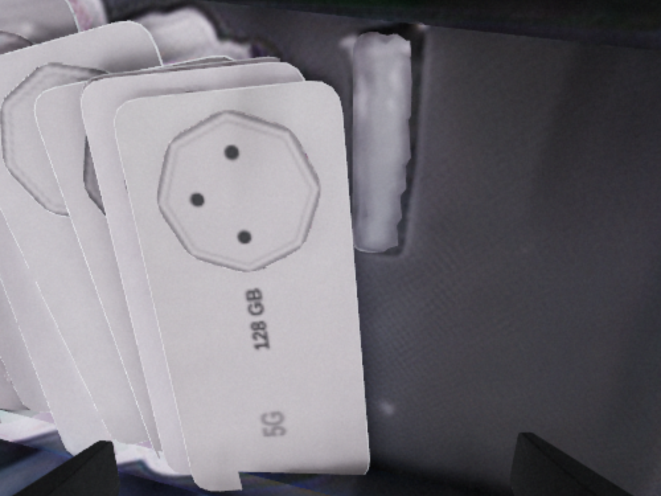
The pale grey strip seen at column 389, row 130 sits 0.158 metres from the camera.
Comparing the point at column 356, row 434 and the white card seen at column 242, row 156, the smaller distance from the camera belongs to the white card seen at column 242, row 156.
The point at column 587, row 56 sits 0.139 metres from the camera.
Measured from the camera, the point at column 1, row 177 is 0.175 metres away.
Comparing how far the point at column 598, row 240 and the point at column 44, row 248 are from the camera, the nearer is the point at column 598, row 240.
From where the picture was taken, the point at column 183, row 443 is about 0.203 metres away.
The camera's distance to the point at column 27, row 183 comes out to 0.175 metres.
